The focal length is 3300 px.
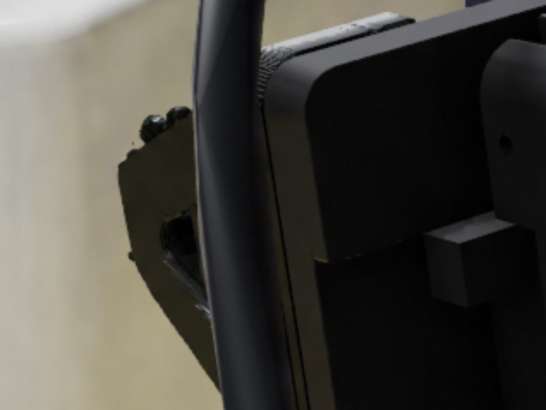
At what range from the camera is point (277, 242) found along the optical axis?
346 mm

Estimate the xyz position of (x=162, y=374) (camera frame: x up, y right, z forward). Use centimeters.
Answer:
(-4.8, -3.2, 94.0)

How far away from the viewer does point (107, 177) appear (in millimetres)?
897

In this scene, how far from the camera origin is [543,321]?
344 millimetres

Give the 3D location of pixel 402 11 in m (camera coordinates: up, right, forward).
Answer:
(0.058, 0.039, 0.995)

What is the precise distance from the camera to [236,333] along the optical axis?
298mm

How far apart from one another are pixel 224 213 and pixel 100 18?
0.582 meters

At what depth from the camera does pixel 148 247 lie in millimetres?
413

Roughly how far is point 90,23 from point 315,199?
1.781 ft

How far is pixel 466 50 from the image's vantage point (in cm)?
34.4

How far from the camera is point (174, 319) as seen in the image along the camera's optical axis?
0.410 meters

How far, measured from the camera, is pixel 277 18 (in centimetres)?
94.3

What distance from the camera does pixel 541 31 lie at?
347 mm

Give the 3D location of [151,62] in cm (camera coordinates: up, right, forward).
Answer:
(3.9, -3.3, 90.0)
